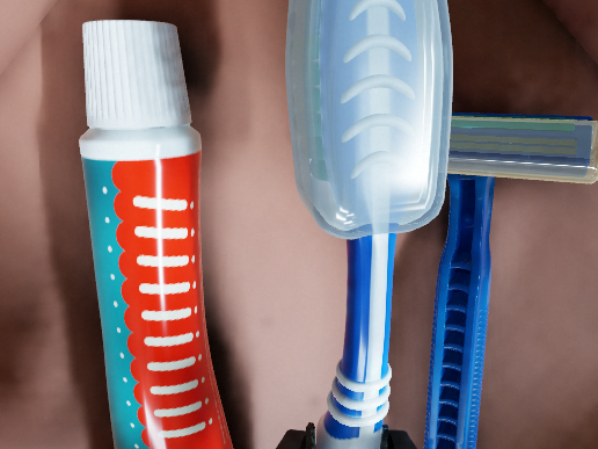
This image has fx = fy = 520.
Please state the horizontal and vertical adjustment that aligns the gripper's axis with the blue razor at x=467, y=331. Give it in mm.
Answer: 24 right, 12 up
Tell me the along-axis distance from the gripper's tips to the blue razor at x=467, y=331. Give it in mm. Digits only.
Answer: 17
